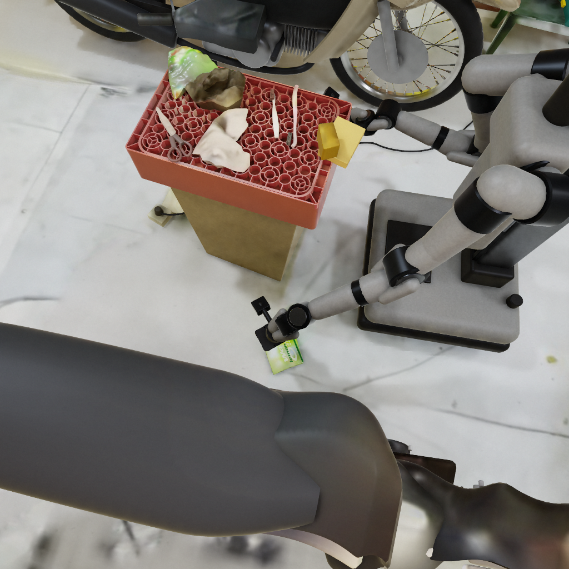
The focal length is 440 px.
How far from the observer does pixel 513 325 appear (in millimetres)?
1320

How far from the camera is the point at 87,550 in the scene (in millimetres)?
1265

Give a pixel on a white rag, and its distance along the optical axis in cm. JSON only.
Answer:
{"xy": [223, 141], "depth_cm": 99.2}

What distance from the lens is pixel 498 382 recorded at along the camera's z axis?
4.796 feet

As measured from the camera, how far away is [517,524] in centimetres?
78.7

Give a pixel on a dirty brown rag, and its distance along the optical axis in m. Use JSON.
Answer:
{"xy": [229, 90], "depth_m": 1.008}

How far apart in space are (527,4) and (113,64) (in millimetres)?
1759

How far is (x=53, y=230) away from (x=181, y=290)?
21.31 inches

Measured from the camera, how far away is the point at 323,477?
0.667m

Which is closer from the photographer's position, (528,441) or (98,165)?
(528,441)

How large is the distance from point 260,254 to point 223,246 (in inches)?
5.90

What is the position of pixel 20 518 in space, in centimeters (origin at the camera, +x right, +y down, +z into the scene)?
(-77.6, 68.6, 129.1)

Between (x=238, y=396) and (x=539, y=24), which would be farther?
(x=539, y=24)

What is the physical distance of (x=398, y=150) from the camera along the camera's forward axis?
5.828ft

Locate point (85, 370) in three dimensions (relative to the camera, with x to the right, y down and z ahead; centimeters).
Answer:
(-31.0, 13.4, 68.6)

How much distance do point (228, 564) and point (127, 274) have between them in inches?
38.60

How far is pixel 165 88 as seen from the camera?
109.3 cm

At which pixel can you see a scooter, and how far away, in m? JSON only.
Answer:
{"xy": [302, 28], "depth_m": 1.588}

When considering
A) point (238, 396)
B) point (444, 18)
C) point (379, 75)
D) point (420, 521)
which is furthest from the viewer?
point (444, 18)

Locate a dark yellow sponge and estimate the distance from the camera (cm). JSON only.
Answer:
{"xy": [328, 145], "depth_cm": 94.5}

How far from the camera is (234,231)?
1324mm
